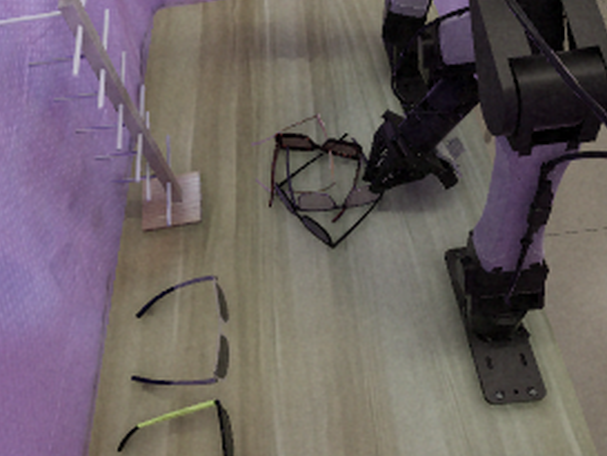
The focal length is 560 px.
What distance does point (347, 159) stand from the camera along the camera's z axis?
3.003 feet

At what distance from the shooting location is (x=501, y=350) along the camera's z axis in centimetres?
74.5

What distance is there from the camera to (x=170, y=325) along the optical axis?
0.807 m

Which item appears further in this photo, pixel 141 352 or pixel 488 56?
pixel 141 352

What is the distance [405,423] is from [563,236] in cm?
110.0

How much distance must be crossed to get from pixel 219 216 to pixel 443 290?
346 millimetres

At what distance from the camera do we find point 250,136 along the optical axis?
95.5cm

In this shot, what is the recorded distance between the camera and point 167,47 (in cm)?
108.3

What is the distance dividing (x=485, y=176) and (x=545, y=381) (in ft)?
0.970

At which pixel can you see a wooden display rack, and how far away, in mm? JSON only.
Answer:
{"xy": [178, 192], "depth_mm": 874}

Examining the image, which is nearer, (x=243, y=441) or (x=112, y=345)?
(x=243, y=441)

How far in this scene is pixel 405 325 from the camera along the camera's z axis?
782 mm

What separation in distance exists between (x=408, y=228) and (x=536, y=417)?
278 mm

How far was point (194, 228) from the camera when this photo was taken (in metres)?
0.878

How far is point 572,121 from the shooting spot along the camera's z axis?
460mm

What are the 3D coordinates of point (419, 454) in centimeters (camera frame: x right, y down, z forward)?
(12.9, 25.2, 71.1)

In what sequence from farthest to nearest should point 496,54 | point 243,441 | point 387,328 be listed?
point 387,328, point 243,441, point 496,54

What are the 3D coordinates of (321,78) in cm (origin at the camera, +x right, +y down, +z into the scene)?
(3.0, -27.7, 100.4)
